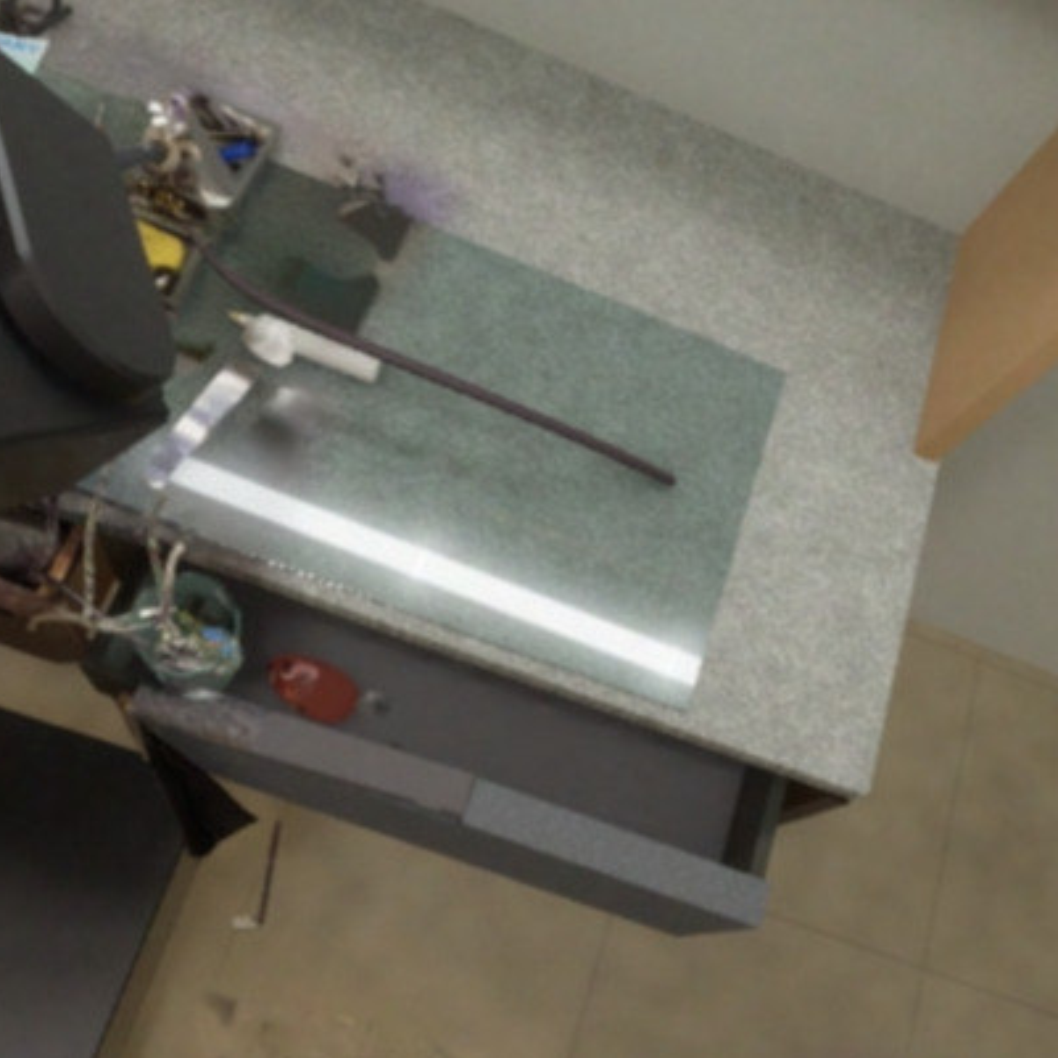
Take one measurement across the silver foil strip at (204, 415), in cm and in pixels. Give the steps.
Physical span ≈ 10.7 cm
Edge pixels: (147, 484), (248, 364)
Apparent span = √((248 - 147)² + (484 - 364)²) = 157 px
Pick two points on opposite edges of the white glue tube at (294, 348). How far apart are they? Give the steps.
Physical span ≈ 9.4 cm
Edge pixels: (245, 329), (374, 381)
Apparent span = √((374 - 245)² + (381 - 329)²) = 139 px
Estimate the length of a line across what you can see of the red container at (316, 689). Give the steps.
Physical span ≈ 7.2 cm
Edge pixels: (267, 665), (353, 708)
Apparent span = √((353 - 267)² + (708 - 665)²) = 96 px
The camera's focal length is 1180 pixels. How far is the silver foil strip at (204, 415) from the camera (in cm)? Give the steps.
Distance from the camera = focal length · physical span / apparent span = 1180 · 10.7 / 157 = 80.4 cm
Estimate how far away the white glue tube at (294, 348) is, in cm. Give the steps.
Distance from the camera = focal length · physical span / apparent span = 1180 · 9.4 / 139 = 79.8 cm
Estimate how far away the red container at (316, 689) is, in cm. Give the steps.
Distance from the camera = focal length · physical span / apparent span = 1180 · 7.2 / 96 = 88.5 cm
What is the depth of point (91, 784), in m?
1.169
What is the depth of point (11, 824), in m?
1.140
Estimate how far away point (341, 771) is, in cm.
79.5
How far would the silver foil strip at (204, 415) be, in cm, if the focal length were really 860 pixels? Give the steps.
Distance from the camera = focal length · physical span / apparent span = 860 · 10.7 / 157 = 58.6 cm
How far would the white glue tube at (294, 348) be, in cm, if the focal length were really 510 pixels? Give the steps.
Distance from the camera = focal length · physical span / apparent span = 510 · 9.4 / 139 = 34.5 cm
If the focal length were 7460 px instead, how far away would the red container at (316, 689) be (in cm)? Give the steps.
Distance from the camera = focal length · physical span / apparent span = 7460 · 7.2 / 96 = 559.5 cm
